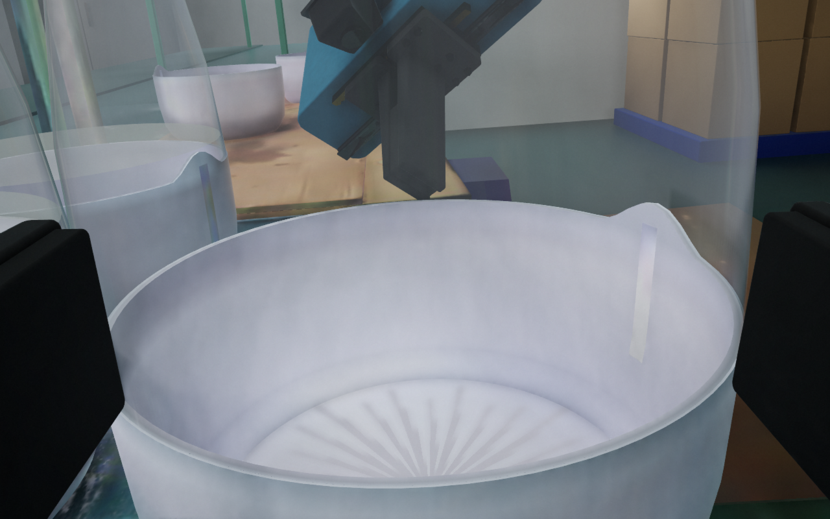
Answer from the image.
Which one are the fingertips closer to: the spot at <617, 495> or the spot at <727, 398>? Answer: the spot at <617, 495>
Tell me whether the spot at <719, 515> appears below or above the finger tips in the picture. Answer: below
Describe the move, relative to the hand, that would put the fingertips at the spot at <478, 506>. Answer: right 9 millimeters, down 42 millimeters, forward 15 millimeters
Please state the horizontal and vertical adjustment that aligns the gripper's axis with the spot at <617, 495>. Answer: right 34 millimeters, down 47 millimeters
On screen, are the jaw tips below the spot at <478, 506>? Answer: no
